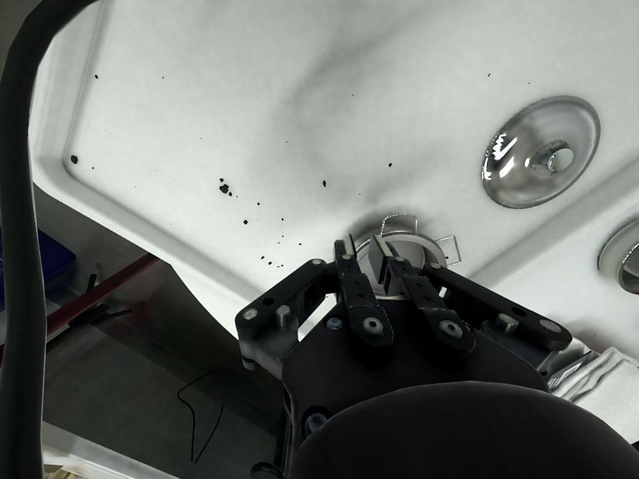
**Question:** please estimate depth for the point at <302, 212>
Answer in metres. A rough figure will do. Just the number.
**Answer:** 0.22

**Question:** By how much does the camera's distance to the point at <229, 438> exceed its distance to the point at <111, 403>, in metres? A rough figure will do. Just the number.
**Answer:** 0.33

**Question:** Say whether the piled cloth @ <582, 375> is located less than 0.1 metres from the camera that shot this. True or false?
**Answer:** False

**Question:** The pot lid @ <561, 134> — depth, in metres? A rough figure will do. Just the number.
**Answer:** 0.17

